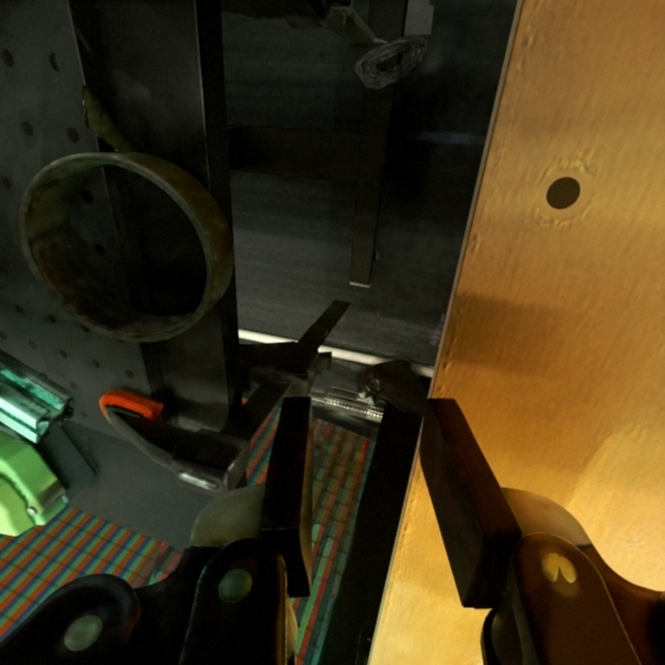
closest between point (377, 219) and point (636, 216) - Point (636, 216)
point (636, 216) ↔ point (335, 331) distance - 107.2 cm
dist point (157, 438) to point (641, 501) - 22.9 cm
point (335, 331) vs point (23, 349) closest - Point (23, 349)
